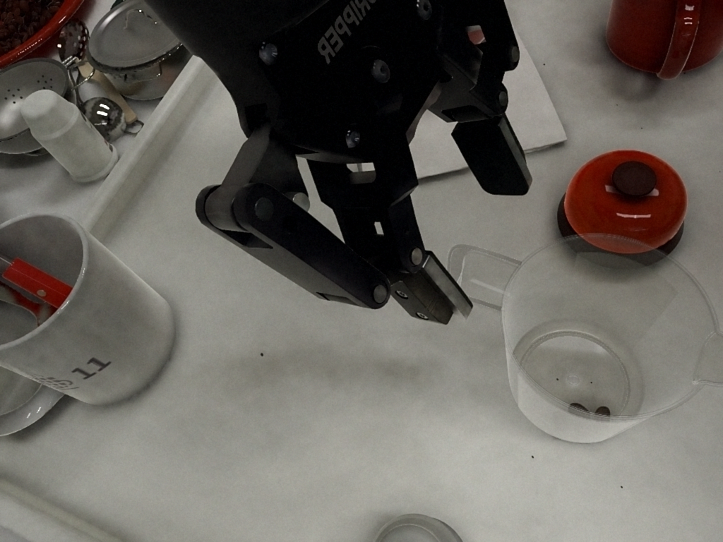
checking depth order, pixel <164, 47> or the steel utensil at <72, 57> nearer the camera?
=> I'd say pixel <164, 47>.
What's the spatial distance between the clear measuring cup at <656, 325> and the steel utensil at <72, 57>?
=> Around 21.5 inches, point to point.
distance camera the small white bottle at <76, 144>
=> Looks like 16.2 inches.
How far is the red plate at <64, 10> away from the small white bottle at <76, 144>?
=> It's about 8.8 inches.
